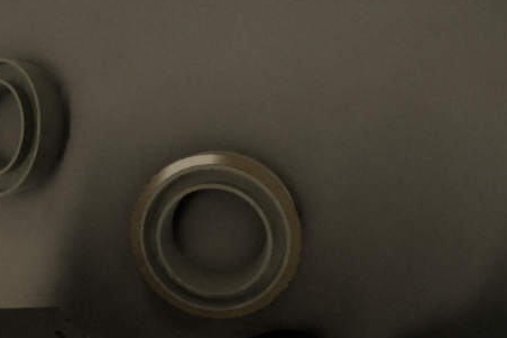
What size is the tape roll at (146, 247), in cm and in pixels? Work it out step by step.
Actual span ~ 4.0 cm
Opposite edges: (189, 156), (242, 315)
Span in pixels = sqrt((242 - 189)**2 + (315 - 156)**2) = 168 px
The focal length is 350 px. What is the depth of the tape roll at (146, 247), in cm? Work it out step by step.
Depth = focal length * actual span / span in pixels = 350 * 4.0 / 168 = 8.3 cm
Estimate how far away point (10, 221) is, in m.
0.091
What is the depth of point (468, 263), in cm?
9.1
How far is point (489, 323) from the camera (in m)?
0.094
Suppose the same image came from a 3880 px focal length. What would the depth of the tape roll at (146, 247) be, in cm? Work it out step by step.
Depth = focal length * actual span / span in pixels = 3880 * 4.0 / 168 = 92.4 cm
